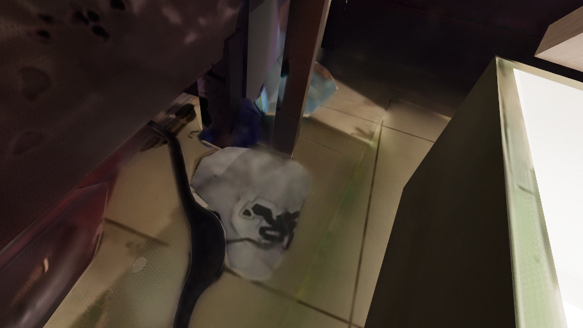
> How far does the camera sit from the spot at <507, 319>? A rough figure will do.
approximately 0.12 m
> Tell me how far it is between the spot at <578, 29> and the flat whitish-grey sheet at <239, 179>. A rough figure will do.
approximately 0.41 m
> camera to the spot at <578, 29> distance pls
A rough figure will do.
approximately 0.24 m
> How far into the scene is the flat whitish-grey sheet at <239, 179>, counting from the camera? A rough figure will do.
approximately 0.44 m
> Check whether the distance from the camera to the spot at <279, 164> exceeds 1 m.
no
